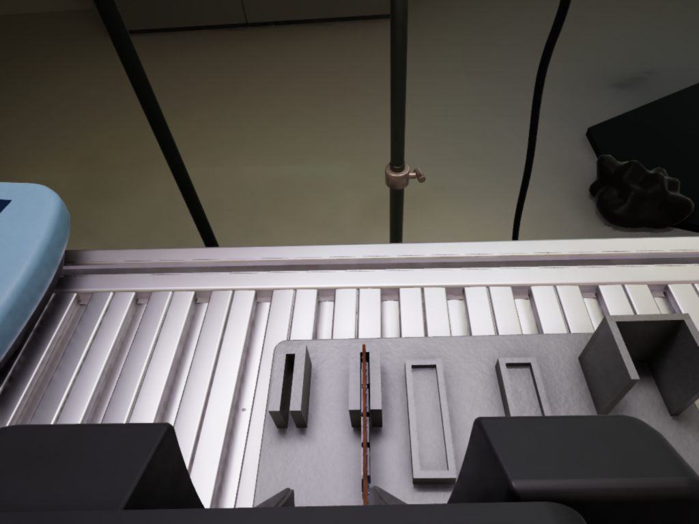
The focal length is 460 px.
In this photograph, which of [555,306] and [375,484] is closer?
[375,484]

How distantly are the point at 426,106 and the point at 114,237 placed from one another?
1.290 meters

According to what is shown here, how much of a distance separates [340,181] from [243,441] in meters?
1.439

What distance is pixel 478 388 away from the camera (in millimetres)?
233

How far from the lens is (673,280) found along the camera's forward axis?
0.905 feet

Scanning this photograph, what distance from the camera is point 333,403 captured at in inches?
9.20

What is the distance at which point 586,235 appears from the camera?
4.544 feet

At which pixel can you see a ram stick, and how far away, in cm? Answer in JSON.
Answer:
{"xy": [364, 380], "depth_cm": 20.8}

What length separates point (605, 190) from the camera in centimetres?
139.1

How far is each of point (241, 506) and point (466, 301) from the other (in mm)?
163

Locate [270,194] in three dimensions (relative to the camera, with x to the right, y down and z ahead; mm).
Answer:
(-276, -238, 1611)

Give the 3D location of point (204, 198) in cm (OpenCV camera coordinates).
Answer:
(-51.1, -22.2, 161.9)

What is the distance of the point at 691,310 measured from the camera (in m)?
0.262

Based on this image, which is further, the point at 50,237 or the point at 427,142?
the point at 427,142

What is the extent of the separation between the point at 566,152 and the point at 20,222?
171.9 cm

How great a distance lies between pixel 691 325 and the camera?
20.4 centimetres

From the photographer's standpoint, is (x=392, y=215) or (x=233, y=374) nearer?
(x=233, y=374)

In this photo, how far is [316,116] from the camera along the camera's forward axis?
1911mm
